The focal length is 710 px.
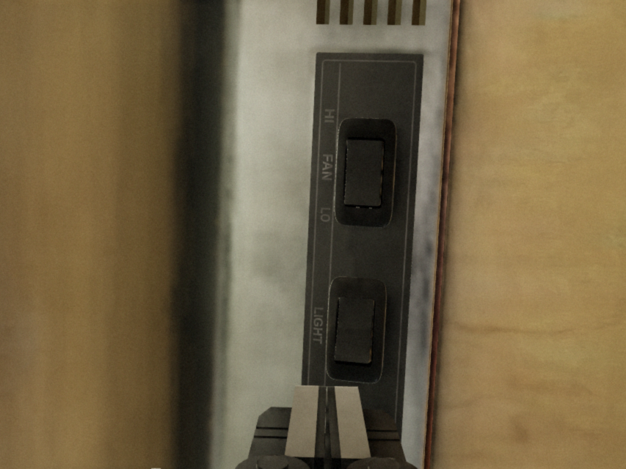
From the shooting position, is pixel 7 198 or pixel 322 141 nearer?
pixel 7 198

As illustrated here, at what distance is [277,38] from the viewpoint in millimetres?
204

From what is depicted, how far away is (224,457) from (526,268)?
10.7cm

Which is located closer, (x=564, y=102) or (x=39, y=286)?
(x=39, y=286)

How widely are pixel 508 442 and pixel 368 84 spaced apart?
11.0 centimetres

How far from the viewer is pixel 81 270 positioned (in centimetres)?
17.1

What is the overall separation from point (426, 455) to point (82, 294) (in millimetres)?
111

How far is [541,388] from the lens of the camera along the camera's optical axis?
203 mm

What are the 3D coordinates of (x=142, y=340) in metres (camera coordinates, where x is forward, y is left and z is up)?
(0.189, 0.045, -0.028)

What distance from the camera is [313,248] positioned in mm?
206

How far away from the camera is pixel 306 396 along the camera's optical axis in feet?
0.48

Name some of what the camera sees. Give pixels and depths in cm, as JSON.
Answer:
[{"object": "range hood light switch", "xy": [351, 313], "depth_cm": 20.2}, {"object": "hood fan switch", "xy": [370, 167], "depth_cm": 19.7}]

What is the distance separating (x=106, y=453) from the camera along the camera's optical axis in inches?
7.18

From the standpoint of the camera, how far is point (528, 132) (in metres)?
0.20

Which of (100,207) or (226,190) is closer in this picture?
(100,207)

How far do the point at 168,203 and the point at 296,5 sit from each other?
0.219ft

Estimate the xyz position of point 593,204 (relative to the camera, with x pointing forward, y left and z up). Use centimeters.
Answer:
(19.6, -7.7, 0.8)

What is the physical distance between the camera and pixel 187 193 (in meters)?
0.20
